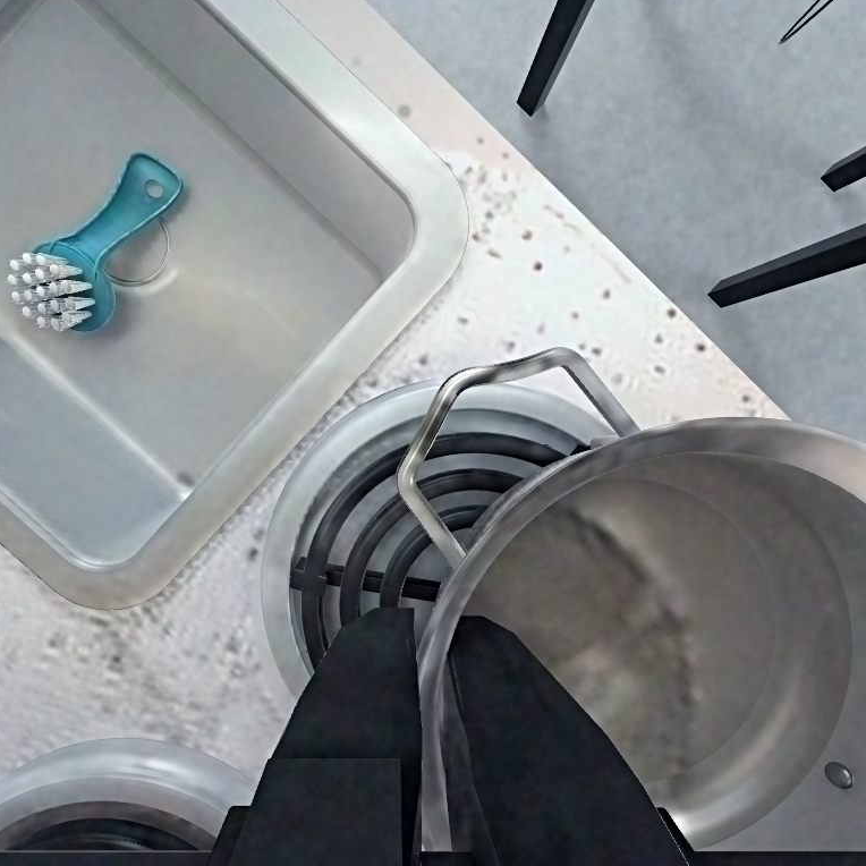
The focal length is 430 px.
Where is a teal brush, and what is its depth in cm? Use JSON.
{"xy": [60, 287], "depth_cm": 17.7}
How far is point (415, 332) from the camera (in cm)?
13.9
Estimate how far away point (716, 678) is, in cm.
9.7
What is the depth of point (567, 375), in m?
0.140
